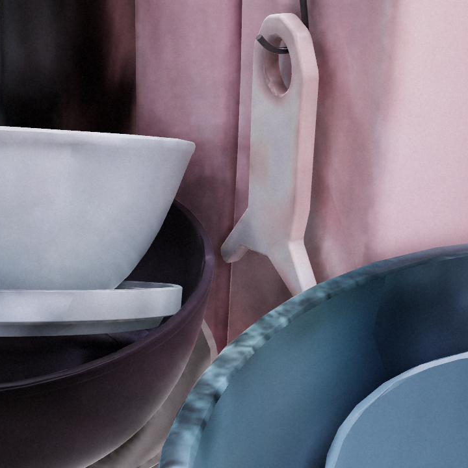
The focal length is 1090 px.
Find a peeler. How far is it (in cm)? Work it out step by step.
Location: (285, 144)
Opposite edges: (269, 258), (270, 14)
Size in the image = √((270 - 269)² + (258 - 14)²) = 244 px
Real size ≈ 8.2 cm
Depth = focal length × real size / size in the image = 1090 × 8.2 / 244 = 36.6 cm
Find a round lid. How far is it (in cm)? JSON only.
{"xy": [142, 298], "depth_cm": 34.0}
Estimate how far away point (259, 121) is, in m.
0.36
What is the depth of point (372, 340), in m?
0.32
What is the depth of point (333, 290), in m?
0.31
